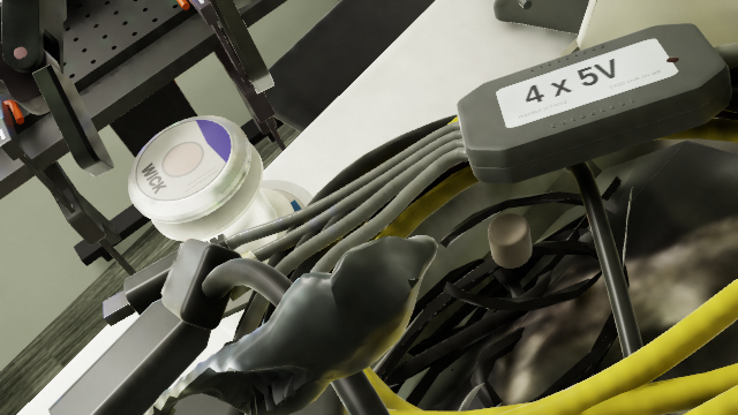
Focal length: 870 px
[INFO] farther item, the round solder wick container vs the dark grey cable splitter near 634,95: round solder wick container
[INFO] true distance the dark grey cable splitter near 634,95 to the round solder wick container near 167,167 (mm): 168
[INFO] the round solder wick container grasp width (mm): 44
